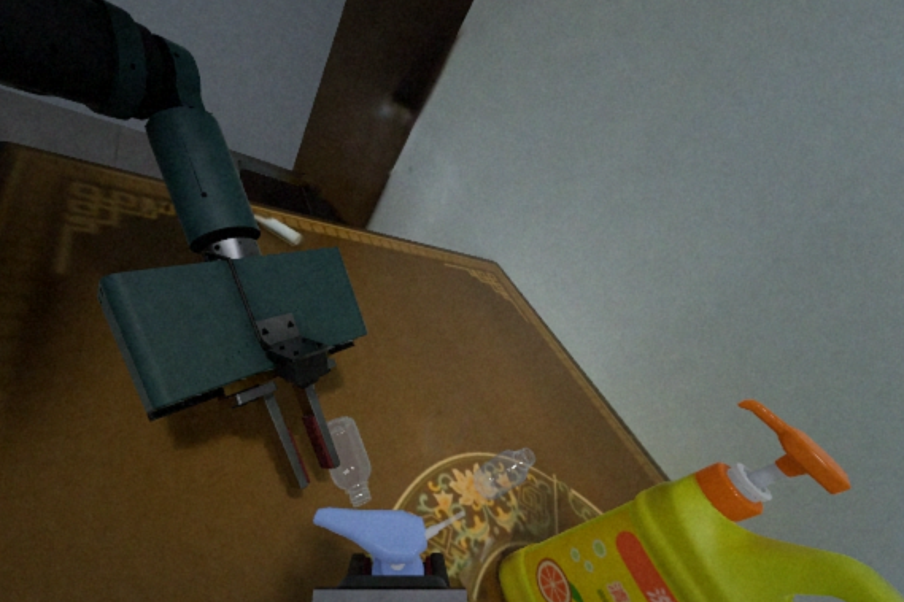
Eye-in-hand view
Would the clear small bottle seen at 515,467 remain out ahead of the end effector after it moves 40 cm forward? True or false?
False
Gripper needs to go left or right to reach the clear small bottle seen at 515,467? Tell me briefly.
Right!
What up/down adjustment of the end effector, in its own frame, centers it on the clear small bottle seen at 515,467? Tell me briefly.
Go 4.3 cm down.
